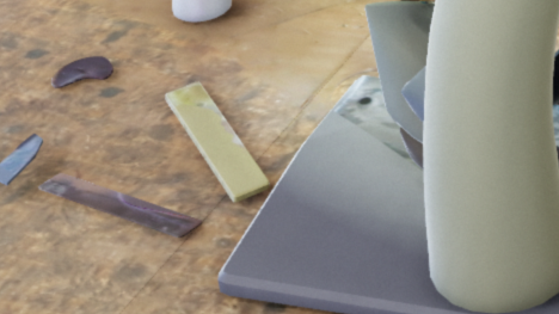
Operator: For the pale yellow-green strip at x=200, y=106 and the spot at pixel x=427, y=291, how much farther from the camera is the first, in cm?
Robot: 16.5 cm.
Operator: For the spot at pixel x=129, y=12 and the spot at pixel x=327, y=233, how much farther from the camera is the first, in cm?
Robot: 21.4 cm.
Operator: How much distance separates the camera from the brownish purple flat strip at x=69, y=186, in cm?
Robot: 115.8 cm.
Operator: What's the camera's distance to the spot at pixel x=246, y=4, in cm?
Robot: 127.7 cm.
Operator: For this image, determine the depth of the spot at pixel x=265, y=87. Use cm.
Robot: 120.7 cm.
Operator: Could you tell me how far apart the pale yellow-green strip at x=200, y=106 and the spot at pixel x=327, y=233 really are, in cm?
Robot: 14.7 cm.
